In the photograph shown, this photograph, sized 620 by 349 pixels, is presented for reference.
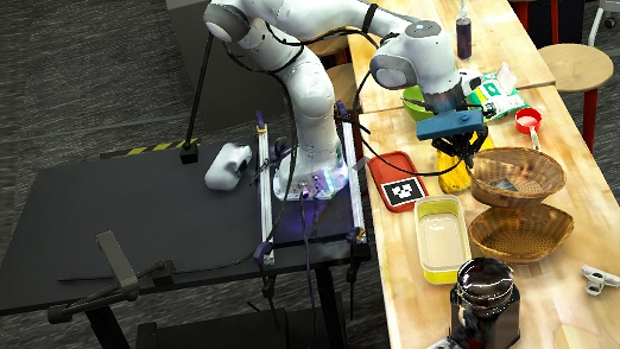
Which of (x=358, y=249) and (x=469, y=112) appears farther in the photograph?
(x=358, y=249)

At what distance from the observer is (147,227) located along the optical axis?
209.6 cm

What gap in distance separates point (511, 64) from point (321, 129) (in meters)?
0.736

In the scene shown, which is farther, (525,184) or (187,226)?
(187,226)

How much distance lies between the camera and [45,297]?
193.8 cm

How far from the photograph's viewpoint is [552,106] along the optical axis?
2.060m

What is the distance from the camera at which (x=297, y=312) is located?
276.0 centimetres

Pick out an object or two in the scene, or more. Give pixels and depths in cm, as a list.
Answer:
- yellow plastic container (443,230): 174.1 cm
- black jar (476,303): 136.1 cm
- brown wicker basket (543,178): 164.3 cm

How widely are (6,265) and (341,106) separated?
42.33 inches

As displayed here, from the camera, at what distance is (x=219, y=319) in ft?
8.800

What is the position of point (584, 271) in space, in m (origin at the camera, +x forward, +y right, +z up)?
(1.551, 0.605, -0.213)

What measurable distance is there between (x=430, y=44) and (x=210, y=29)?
0.506 meters

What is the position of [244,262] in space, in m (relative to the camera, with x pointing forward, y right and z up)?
(1.923, -0.174, -0.235)

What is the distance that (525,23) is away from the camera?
130.10 inches

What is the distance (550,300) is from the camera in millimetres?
1527

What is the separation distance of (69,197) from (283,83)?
823mm

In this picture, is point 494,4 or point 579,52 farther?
point 579,52

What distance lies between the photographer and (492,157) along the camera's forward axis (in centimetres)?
164.4
